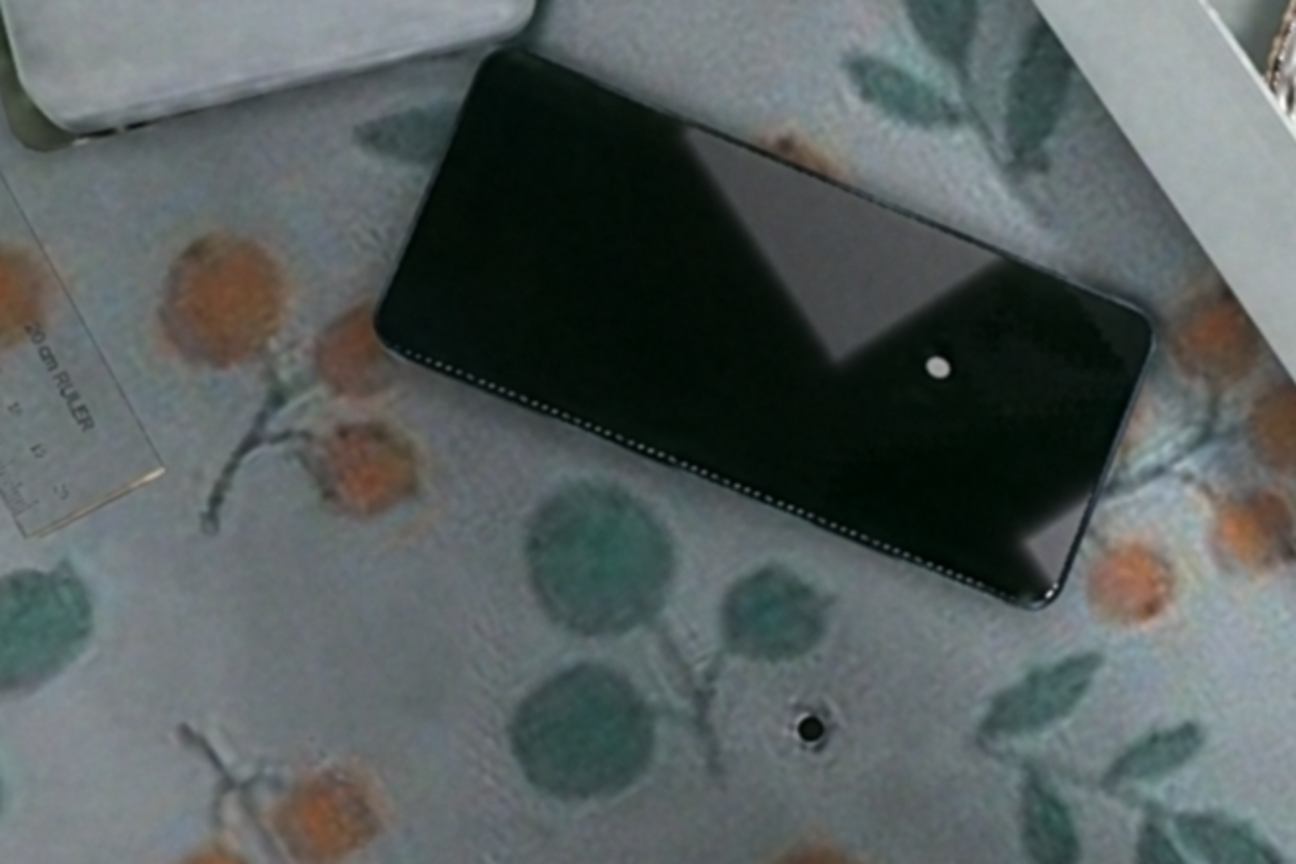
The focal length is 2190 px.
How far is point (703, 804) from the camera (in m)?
0.479
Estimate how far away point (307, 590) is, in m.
0.473
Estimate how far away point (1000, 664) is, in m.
0.487
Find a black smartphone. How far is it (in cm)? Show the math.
Location: (864, 381)
Edge pixels: (424, 188), (1109, 469)
Span in pixels = sqrt((1109 - 424)^2 + (469 - 188)^2) = 740 px
Real span: about 16.0 cm
Depth = focal length * real span / span in pixels = 2190 * 16.0 / 740 = 47.4 cm
